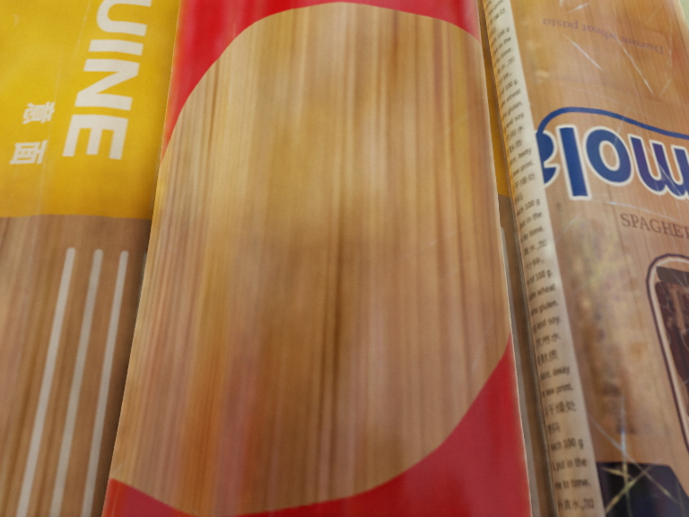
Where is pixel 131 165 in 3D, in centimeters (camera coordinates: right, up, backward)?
(-5.5, 2.4, -15.6)

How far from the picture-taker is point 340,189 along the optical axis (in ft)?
0.387

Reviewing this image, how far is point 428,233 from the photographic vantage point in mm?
120

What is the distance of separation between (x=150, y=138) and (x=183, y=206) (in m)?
0.035

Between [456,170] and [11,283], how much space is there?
10.4cm

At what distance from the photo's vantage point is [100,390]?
0.131 m

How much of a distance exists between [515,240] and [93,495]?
0.110 meters

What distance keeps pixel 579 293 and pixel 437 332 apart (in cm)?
4.0

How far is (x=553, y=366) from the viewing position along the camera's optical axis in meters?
0.131

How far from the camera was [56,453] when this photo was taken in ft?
0.408

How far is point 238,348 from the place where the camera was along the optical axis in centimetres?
10.6

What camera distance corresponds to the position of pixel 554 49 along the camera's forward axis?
162 millimetres

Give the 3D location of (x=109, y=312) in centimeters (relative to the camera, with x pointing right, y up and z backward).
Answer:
(-5.4, -1.2, -13.9)

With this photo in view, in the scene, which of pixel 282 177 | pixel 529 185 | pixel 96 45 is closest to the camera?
pixel 282 177

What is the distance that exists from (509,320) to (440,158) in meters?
0.037

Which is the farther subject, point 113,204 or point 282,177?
point 113,204

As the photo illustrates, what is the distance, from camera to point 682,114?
0.166 m

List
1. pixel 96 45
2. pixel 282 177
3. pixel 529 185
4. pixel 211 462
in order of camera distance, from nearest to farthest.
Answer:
pixel 211 462 < pixel 282 177 < pixel 529 185 < pixel 96 45

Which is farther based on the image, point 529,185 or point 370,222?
point 529,185

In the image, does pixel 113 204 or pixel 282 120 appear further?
pixel 113 204

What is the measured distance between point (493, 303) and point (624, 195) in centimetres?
5.1

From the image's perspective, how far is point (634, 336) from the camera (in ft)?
0.419

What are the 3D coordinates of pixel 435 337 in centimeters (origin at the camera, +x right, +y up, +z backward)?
(1.7, -1.4, -11.1)
